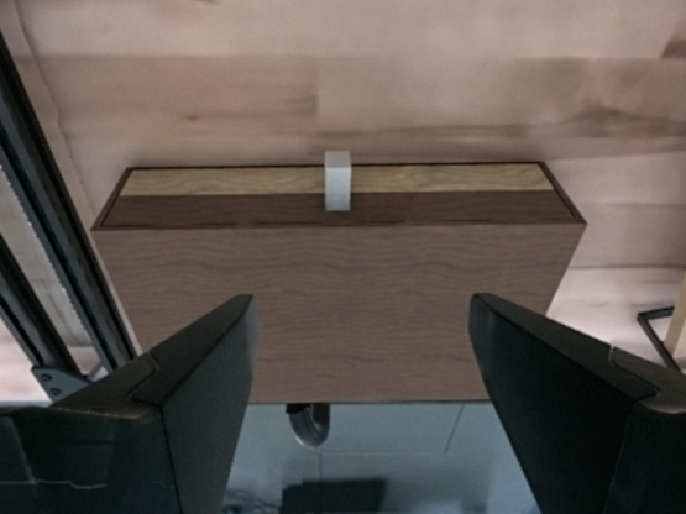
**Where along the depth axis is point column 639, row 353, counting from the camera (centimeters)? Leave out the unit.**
41.2

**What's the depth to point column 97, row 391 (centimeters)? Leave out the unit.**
6.2

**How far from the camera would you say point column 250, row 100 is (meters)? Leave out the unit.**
0.246

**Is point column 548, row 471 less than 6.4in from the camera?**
yes

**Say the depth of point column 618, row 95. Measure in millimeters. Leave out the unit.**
255

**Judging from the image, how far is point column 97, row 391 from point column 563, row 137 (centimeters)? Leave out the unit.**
27.4

